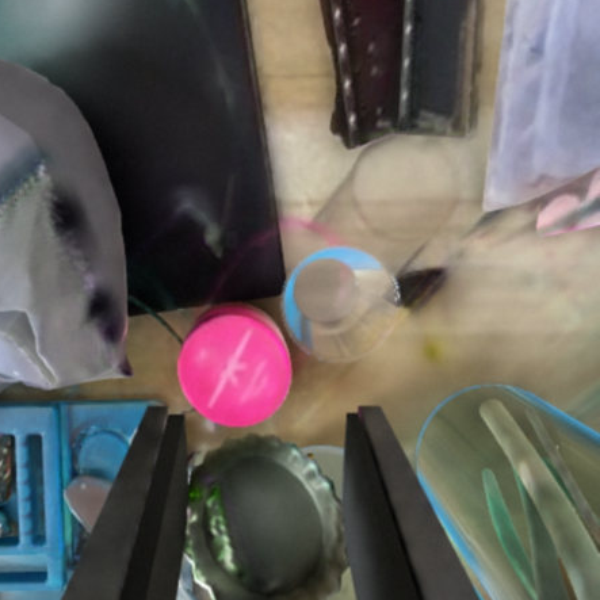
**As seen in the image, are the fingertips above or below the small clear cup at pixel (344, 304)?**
Below.

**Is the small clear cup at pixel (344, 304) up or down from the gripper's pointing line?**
Down.

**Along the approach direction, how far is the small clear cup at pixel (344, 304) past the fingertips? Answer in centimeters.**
About 12.9 cm.

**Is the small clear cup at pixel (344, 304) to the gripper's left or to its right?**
Right.

